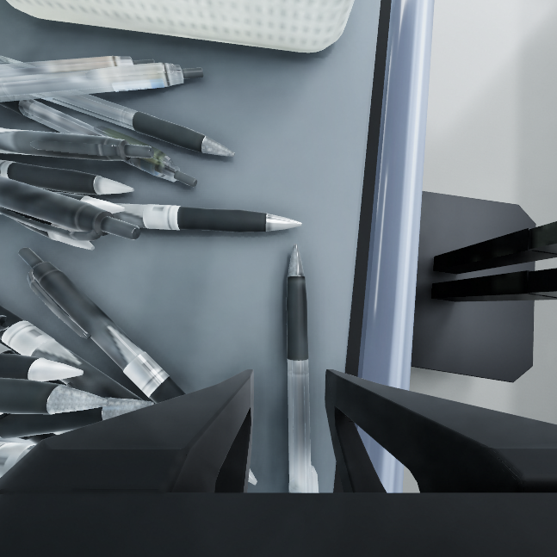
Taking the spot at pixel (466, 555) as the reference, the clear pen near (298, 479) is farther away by 8.9 cm.
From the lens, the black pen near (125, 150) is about 11.4 cm away.
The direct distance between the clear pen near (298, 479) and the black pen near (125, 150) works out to 15.3 cm.
